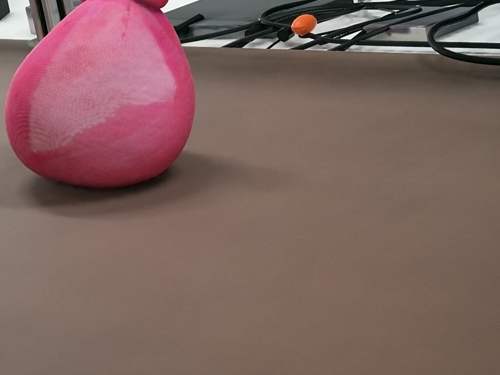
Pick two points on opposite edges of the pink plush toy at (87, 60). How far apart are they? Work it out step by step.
Real size ≈ 13.9 cm
Opposite edges: (27, 56), (190, 68)
Size in the image = √((190 - 27)² + (68 - 56)²) = 163 px
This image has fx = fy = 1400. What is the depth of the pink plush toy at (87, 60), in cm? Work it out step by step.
Distance from the camera = focal length · real size / size in the image = 1400 · 13.9 / 163 = 119.4 cm
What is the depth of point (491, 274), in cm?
87.9
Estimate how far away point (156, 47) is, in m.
1.16
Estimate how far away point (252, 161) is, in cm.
119.3
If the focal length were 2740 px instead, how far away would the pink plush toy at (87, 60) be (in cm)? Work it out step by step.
Distance from the camera = focal length · real size / size in the image = 2740 · 13.9 / 163 = 233.7 cm
